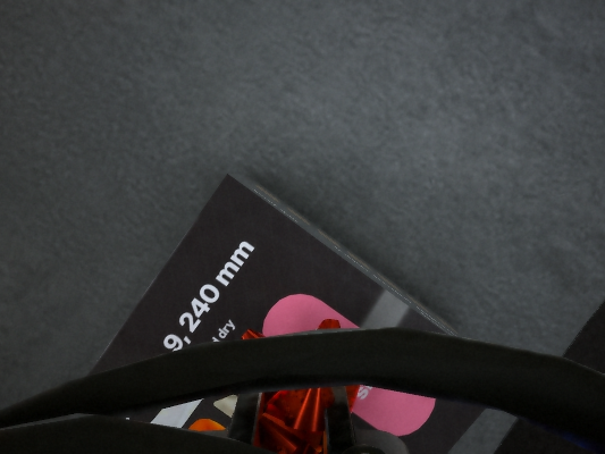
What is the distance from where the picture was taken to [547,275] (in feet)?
0.68

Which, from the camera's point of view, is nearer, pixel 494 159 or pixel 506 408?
pixel 506 408

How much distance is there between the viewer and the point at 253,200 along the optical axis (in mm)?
144

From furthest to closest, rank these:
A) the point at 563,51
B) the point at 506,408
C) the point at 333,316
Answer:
the point at 563,51 → the point at 333,316 → the point at 506,408

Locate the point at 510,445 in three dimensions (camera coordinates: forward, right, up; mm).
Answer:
(1014, 510, -537)

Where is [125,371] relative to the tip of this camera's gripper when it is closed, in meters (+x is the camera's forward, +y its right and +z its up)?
(-0.090, -0.015, 0.040)

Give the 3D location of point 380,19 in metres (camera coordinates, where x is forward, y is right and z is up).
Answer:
(0.187, 0.036, 0.094)

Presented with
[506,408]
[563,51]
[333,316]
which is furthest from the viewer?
[563,51]

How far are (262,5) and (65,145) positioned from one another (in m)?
0.12

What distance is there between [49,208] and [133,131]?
5.9 centimetres

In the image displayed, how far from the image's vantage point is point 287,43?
19.0cm

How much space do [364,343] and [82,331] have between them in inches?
8.76

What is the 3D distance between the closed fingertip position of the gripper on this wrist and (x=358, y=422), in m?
0.04

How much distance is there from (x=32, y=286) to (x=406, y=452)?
7.99 inches

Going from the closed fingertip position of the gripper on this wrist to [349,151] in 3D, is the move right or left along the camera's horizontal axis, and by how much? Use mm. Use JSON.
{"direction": "right", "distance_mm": 25}

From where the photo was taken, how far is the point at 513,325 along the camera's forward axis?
0.688 feet

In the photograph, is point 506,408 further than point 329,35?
No

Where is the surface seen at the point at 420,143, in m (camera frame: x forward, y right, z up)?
(0.196, 0.056, 0.040)

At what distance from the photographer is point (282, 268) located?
0.15 meters

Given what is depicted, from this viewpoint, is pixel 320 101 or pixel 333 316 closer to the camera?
pixel 333 316

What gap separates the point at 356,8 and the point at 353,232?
0.10 m

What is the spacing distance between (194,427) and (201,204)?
9.9cm

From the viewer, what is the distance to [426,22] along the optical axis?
18.7cm

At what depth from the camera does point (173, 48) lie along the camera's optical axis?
191 mm

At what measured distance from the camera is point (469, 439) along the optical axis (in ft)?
0.73

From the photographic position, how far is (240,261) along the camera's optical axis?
149mm

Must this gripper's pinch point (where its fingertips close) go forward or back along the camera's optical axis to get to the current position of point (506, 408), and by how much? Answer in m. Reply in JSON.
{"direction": "back", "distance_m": 0.101}
